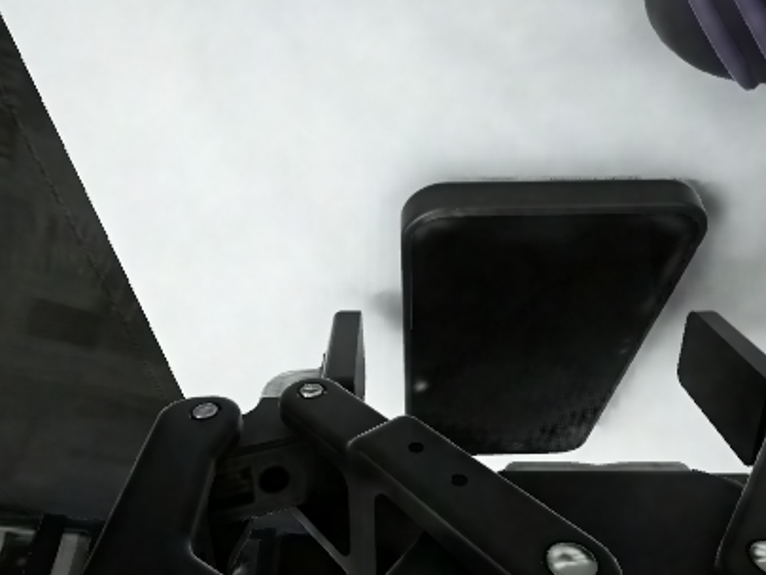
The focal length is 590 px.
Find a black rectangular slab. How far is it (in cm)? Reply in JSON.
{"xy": [583, 290], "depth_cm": 14.5}
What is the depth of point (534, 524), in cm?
7.4
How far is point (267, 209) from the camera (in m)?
0.133
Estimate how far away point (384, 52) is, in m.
0.104
